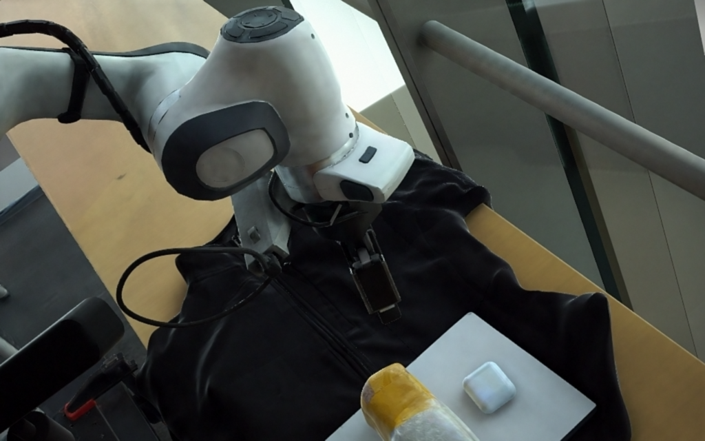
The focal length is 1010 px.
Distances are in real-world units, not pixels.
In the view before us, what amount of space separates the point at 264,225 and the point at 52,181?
918 mm

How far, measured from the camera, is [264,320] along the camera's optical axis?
1275mm

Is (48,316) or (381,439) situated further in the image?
(48,316)

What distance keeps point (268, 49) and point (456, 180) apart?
1.721 ft

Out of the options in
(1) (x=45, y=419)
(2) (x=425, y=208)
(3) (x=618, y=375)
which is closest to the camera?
(1) (x=45, y=419)

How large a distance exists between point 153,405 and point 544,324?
0.56 meters

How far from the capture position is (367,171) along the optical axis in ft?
2.97

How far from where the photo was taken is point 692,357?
1041 mm

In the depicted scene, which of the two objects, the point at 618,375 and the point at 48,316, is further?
the point at 48,316

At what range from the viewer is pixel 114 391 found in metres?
1.33

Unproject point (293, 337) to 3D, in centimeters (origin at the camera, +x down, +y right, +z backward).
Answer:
(14.3, -7.2, -124.5)

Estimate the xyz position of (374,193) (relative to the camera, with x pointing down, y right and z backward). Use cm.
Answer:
(-2.4, 2.0, -90.0)

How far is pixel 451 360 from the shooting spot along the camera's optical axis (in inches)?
44.45

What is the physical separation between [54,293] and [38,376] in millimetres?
2336

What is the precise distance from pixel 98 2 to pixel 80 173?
57.9cm

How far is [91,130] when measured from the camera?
1808mm

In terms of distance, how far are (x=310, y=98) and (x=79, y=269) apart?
2.08 meters

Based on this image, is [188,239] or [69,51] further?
[188,239]

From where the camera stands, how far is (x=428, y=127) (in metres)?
1.47

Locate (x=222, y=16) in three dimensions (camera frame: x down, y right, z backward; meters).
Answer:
(-0.384, -0.244, -1.904)

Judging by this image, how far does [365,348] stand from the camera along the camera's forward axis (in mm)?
1192

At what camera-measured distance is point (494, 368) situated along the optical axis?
1.07 metres

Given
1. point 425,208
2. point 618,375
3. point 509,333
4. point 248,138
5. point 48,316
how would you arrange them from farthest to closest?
1. point 48,316
2. point 425,208
3. point 509,333
4. point 618,375
5. point 248,138
